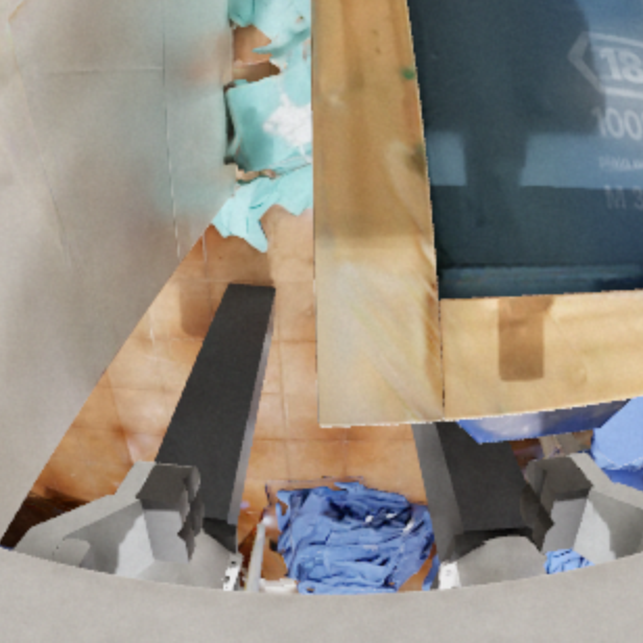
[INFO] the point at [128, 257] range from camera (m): 0.60
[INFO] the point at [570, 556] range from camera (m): 1.02
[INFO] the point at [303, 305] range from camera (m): 1.49
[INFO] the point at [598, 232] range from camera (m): 0.17
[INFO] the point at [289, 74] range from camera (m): 1.02
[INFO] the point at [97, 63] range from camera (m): 0.46
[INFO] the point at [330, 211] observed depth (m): 0.14
